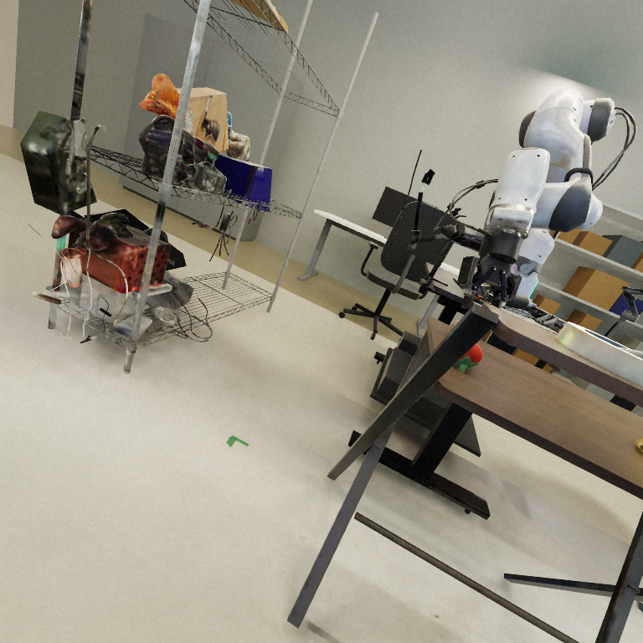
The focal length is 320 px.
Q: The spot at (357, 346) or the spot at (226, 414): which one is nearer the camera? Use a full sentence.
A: The spot at (357, 346) and the spot at (226, 414) differ in depth, and the closer of them is the spot at (226, 414).
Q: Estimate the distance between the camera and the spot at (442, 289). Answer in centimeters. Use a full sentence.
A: From the look of it, the spot at (442, 289) is 101.3 centimetres from the camera.
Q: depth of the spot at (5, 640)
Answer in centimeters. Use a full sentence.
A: The spot at (5, 640) sits 57.0 centimetres from the camera.
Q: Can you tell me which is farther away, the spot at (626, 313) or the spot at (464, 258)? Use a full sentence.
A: Between the spot at (626, 313) and the spot at (464, 258), the greater distance from the camera belongs to the spot at (626, 313).
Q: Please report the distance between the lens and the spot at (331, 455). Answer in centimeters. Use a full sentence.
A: The depth at the spot at (331, 455) is 129.5 centimetres.
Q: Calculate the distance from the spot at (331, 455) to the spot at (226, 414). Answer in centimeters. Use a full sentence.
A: A straight line from the spot at (331, 455) to the spot at (226, 414) would be 45.1 centimetres long.
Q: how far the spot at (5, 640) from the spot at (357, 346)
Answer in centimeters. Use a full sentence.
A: The distance of the spot at (5, 640) from the spot at (357, 346) is about 209.1 centimetres.
